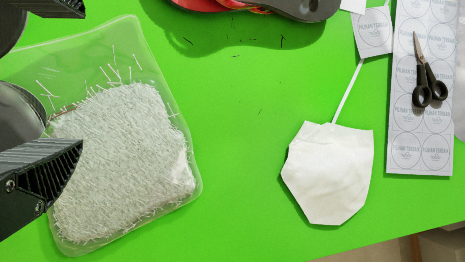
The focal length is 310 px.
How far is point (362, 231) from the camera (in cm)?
38.0
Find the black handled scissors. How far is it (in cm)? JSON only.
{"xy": [425, 75], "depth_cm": 39.4}
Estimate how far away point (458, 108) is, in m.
0.412
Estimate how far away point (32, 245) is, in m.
0.289
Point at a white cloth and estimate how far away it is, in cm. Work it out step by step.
Pixel: (322, 183)
Edges: (317, 223), (333, 126)
Apparent size = sqrt((333 - 317)^2 + (223 - 126)^2) = 98 px
Actual size: about 11.3 cm
Depth = focal length * actual size / apparent size = 310 * 11.3 / 98 = 35.7 cm
